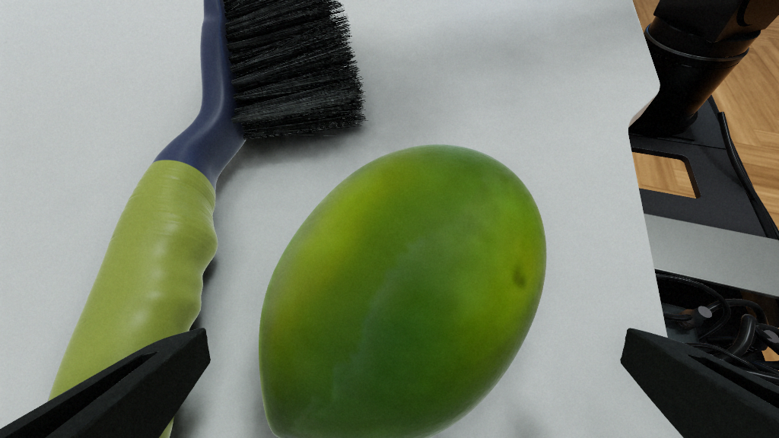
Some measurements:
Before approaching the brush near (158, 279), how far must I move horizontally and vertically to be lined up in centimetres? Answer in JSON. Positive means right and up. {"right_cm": -7.3, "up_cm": 0.6}
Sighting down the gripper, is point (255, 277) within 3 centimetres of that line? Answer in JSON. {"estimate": false}
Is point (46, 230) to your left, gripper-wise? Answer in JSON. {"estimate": true}
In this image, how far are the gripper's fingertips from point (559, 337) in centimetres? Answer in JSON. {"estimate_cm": 6.7}
